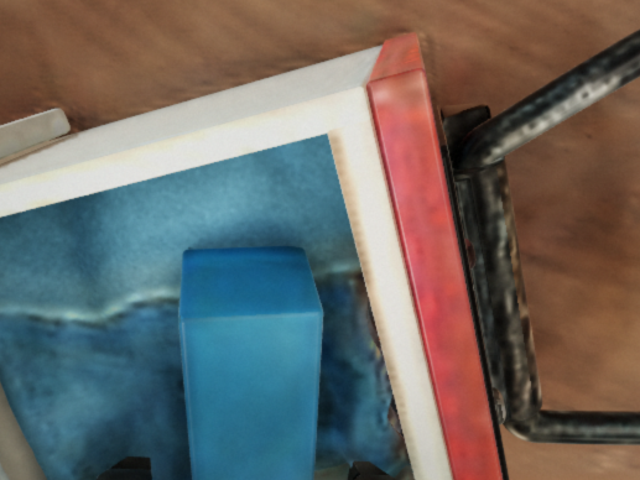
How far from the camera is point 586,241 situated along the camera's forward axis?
0.599ft

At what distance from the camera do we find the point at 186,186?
0.451ft

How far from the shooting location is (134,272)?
0.142m

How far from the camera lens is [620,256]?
0.600 feet

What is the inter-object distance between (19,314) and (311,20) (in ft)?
0.353

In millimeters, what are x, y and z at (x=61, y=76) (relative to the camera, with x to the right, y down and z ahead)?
(-78, -49, 185)

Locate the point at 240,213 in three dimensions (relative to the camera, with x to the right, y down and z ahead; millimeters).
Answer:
(-18, -6, 139)

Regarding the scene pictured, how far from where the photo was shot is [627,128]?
17.0 centimetres

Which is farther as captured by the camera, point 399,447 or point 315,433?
point 399,447

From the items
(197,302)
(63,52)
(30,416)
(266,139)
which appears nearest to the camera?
(266,139)

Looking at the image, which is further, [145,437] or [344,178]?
[145,437]

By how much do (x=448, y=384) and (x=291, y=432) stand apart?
0.140 ft

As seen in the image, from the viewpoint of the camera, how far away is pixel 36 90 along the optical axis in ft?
0.614

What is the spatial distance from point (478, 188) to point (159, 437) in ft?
0.354

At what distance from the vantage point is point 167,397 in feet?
0.530

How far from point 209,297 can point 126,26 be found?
3.80 inches

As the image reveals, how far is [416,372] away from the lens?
0.348 ft
